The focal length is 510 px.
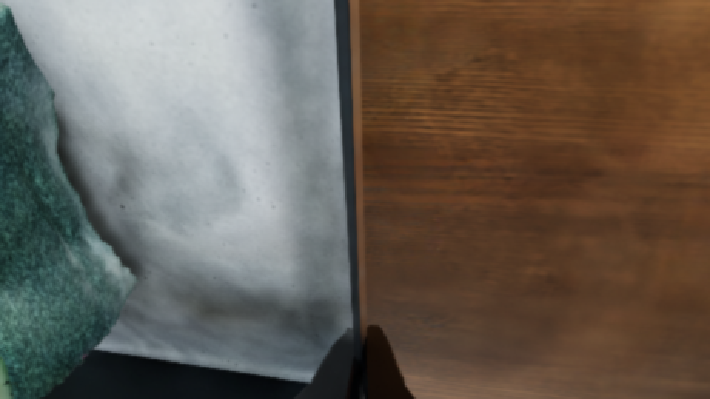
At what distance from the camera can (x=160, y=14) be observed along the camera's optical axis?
0.098 meters

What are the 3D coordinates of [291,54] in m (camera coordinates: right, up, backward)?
(-0.013, 0.030, -0.104)

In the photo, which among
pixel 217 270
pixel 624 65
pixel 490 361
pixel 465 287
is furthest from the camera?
pixel 490 361

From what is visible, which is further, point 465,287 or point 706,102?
point 465,287

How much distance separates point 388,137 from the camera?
184 mm

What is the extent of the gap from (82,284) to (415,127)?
113 mm

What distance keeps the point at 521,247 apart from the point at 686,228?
61 mm

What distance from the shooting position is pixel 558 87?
15.8 centimetres

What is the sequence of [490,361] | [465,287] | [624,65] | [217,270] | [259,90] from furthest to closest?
[490,361], [465,287], [217,270], [624,65], [259,90]

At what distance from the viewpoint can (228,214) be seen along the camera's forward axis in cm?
14.4

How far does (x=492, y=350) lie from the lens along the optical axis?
0.883 feet

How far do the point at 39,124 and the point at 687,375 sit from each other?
0.295 metres

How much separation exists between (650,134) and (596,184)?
2.6cm

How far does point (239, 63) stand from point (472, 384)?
253mm

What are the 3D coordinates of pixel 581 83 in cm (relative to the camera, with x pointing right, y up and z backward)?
(7.2, 3.7, -15.5)

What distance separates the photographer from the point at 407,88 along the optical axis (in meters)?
0.168

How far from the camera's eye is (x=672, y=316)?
22.4cm

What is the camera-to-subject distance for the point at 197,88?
11.1 cm

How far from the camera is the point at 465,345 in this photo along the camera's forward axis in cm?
27.1

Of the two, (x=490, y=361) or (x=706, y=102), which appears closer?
(x=706, y=102)

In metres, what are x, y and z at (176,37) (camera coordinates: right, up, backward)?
(-0.035, 0.032, -0.101)

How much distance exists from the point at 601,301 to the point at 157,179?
193 mm

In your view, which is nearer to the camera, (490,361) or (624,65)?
(624,65)
